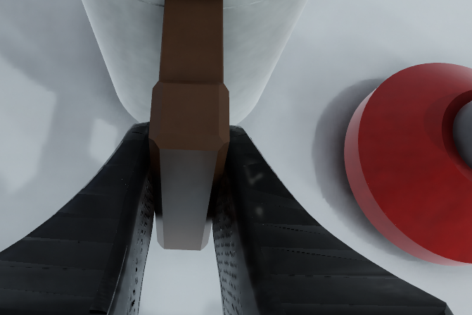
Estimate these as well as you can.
Is the fingertip distance to the red dome seen at column 421, row 185 shorter than 8 inches?
Yes
